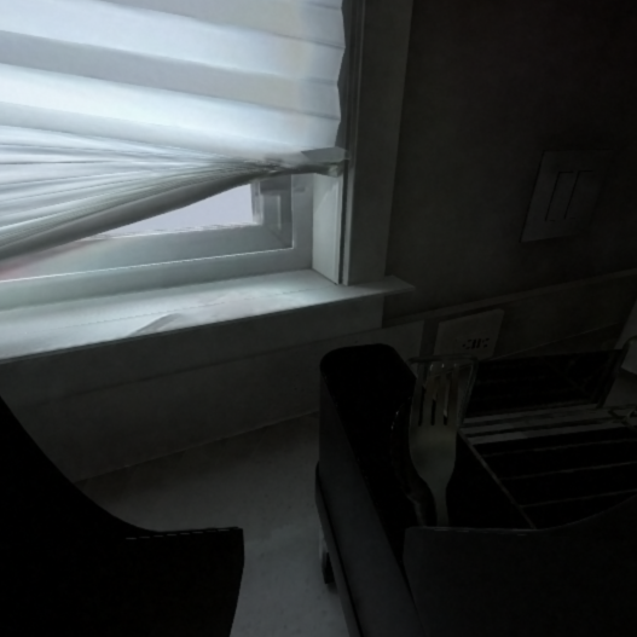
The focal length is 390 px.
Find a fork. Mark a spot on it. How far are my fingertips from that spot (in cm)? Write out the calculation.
Where the fingertips would meet: pixel (323, 542), depth ≈ 10.9 cm
Fork: pixel (438, 456), depth ≈ 19.7 cm
Forward = object depth - fingertip depth = 19.7 - 10.9 = 8.8 cm
Right of the fingertips ≈ 6.2 cm
Down from the fingertips ≈ 0.2 cm
Straight-line distance = √(forward² + right² + down²) = √(8.8² + 6.2² + 0.2²) = 10.8 cm
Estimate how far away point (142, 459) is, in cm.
44.3
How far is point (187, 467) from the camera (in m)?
0.437
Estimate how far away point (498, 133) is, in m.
0.481
